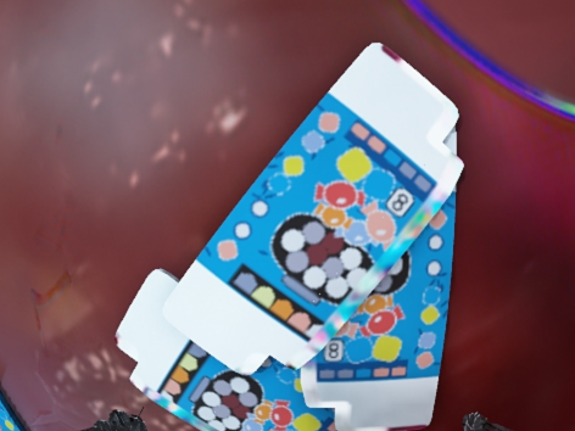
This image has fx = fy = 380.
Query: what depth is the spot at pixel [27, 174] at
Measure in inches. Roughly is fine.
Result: 6 inches.
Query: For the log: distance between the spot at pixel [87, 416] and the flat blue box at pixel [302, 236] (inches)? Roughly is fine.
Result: 6 inches.
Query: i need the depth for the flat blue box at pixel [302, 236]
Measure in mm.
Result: 138 millimetres.
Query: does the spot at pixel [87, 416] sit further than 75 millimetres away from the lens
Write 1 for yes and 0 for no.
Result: 1
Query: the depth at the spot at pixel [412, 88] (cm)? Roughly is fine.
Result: 13 centimetres.
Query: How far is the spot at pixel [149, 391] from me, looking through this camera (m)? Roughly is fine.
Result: 0.16 metres.
